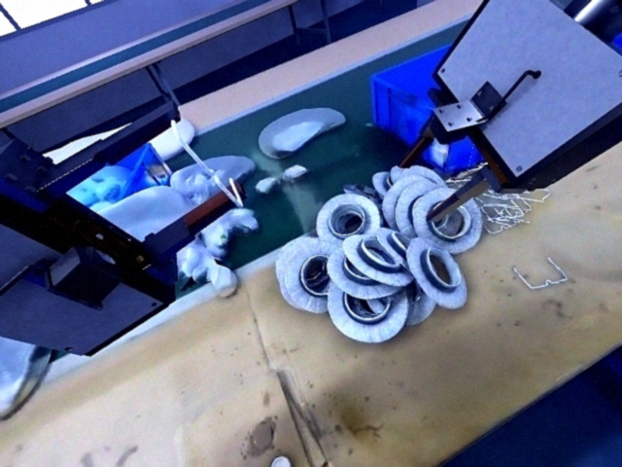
Tell me if pixel (x=408, y=143) is nearer to the camera than 50 centimetres.
1: No
2: Yes
1
Tell me if the piled ring at (x=373, y=217) is nearer to the camera than 80 centimetres.
1: No
2: Yes
2
Tell me if pixel (x=186, y=460) is nearer to the camera than 90 centimetres.
1: No
2: Yes
2
Tell me if pixel (x=41, y=416) is nearer to the camera than 100 centimetres.
1: Yes
2: No
1
Tell me if pixel (x=251, y=241) is nearer to the camera than 30 centimetres.
1: No
2: Yes
1
Tell me if pixel (x=616, y=435) is nearer to the camera than 200 centimetres.
1: Yes
2: No
1
